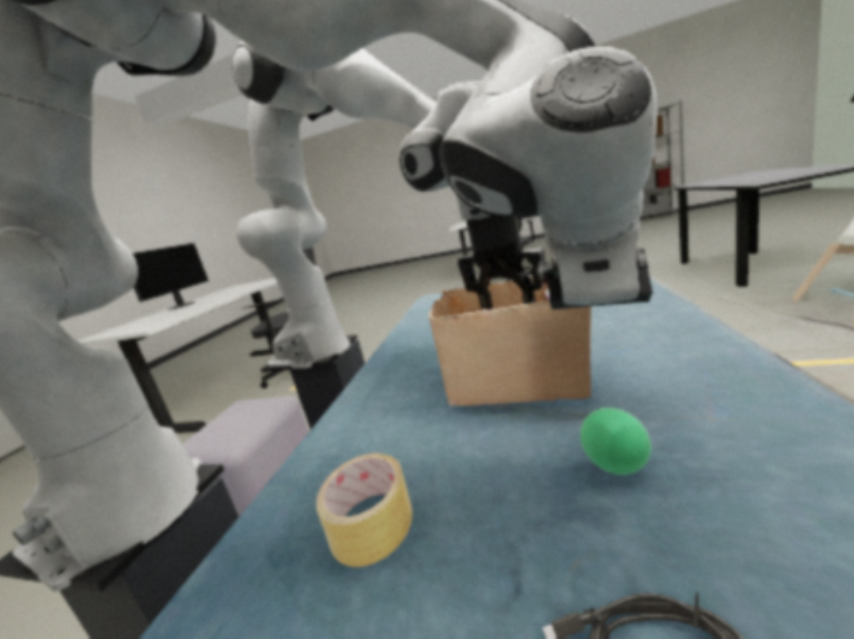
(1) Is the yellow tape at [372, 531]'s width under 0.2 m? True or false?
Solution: True
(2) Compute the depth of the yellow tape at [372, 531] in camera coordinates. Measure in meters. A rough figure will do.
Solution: Approximately 0.32 m
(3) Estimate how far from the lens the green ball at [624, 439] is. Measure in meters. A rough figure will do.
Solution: Approximately 0.33 m
